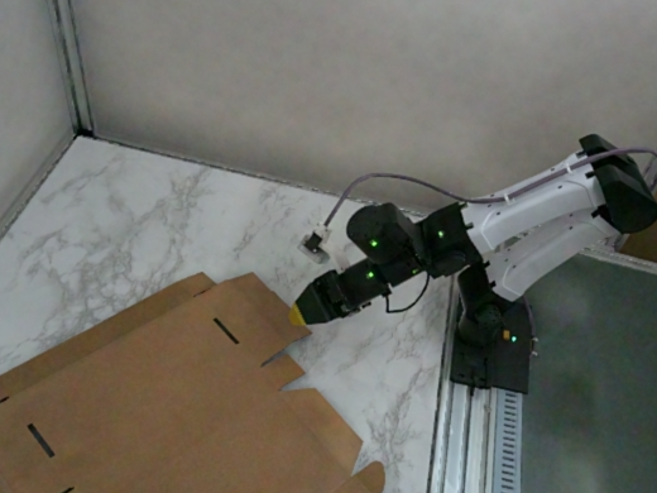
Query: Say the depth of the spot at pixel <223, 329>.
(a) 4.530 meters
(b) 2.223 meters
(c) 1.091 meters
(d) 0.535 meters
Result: (c)
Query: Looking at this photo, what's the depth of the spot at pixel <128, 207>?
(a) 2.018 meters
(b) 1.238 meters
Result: (b)
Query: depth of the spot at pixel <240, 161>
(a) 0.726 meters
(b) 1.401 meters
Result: (b)
